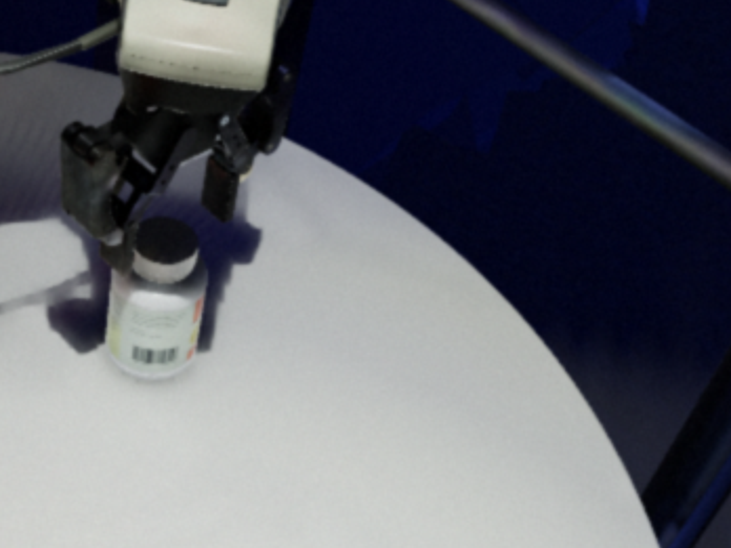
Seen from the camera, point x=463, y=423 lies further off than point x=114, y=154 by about 7 in.
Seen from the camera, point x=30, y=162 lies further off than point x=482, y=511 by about 5 in.
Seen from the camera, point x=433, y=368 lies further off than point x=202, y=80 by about 12 in.
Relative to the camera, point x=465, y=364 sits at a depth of 34 in.
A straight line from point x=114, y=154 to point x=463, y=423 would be 12 in long.
